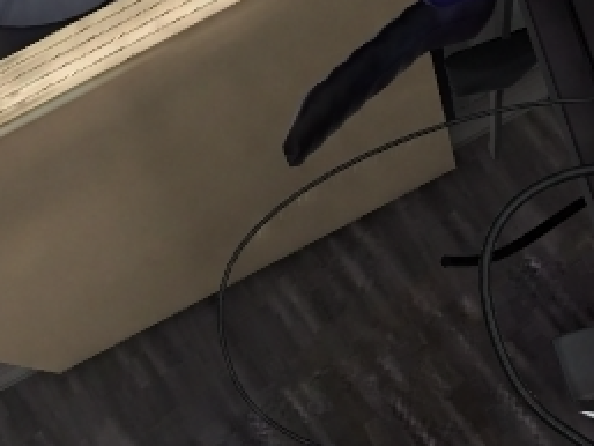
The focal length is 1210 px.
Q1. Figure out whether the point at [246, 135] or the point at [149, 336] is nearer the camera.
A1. the point at [246, 135]

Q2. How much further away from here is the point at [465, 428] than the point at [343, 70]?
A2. approx. 0.76 meters

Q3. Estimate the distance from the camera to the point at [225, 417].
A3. approx. 1.26 meters

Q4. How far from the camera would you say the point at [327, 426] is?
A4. approx. 1.24 meters

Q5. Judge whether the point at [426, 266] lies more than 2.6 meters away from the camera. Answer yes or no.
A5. no

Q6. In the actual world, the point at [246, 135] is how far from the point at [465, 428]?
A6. approx. 0.47 meters

